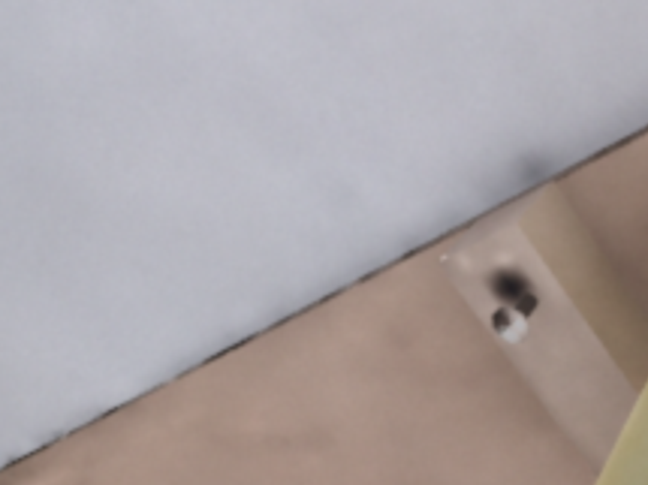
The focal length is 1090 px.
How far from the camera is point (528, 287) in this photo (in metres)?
0.184

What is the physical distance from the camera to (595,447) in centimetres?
19.5

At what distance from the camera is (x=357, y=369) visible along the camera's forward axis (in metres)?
0.246

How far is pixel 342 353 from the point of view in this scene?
246mm

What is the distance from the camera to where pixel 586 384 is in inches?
7.42
